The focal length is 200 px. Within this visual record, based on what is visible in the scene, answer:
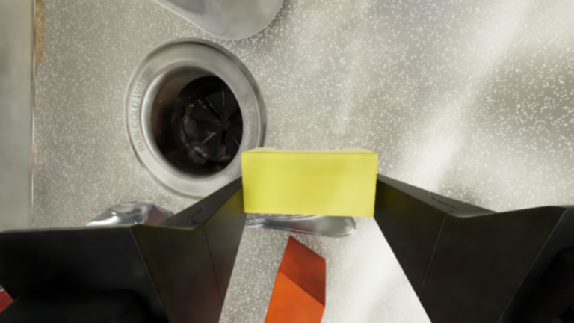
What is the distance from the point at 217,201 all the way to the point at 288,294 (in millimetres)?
81

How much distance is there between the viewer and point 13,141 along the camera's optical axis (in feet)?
0.54

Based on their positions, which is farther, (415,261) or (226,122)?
(226,122)

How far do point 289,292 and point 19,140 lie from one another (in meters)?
0.25

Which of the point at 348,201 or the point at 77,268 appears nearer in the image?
the point at 77,268

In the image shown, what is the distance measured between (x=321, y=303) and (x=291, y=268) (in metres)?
0.02

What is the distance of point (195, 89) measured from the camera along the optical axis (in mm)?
192

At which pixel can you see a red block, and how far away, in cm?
[294, 268], 12.5 cm

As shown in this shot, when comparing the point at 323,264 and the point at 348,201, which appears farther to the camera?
the point at 323,264

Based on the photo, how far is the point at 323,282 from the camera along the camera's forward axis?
12.8 cm

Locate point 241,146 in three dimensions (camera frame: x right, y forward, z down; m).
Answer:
(-0.035, 0.153, -0.011)

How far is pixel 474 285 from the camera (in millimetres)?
53

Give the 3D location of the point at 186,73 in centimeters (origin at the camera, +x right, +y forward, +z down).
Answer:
(-8.3, 16.6, -7.3)

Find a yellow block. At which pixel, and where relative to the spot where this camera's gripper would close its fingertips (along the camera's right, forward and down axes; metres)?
(279,175), offset (-0.012, -0.021, -0.006)

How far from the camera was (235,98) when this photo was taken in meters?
0.19

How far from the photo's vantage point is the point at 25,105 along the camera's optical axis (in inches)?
6.49

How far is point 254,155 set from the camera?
89mm

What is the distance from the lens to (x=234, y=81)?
0.14 m

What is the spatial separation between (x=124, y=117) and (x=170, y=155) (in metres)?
0.05
